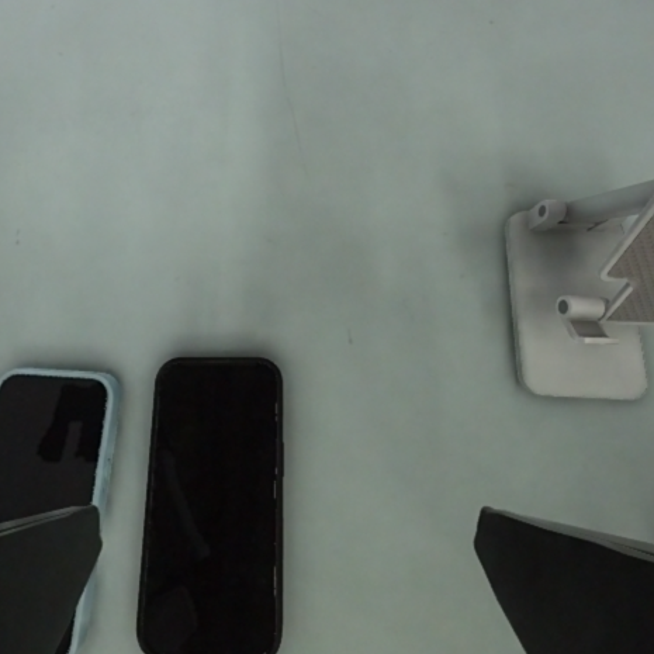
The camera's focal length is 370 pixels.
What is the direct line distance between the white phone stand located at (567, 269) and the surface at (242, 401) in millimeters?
Approx. 208 millimeters

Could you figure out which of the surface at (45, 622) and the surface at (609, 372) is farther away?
The surface at (609, 372)

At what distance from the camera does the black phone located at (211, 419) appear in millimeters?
Approx. 212 millimeters

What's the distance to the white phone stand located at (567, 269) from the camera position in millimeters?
Approx. 240 millimeters

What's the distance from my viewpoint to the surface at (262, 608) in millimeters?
Approx. 204 millimeters

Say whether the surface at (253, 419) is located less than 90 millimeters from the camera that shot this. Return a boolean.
False

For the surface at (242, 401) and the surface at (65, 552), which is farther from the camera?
The surface at (242, 401)

